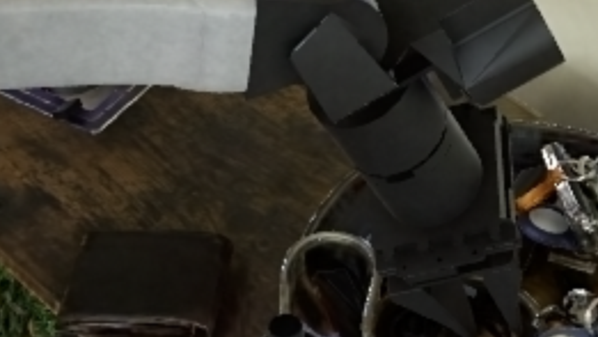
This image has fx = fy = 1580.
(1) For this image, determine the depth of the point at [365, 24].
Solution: 71.6 centimetres
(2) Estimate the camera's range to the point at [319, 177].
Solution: 108.5 centimetres
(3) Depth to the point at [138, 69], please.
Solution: 71.2 centimetres
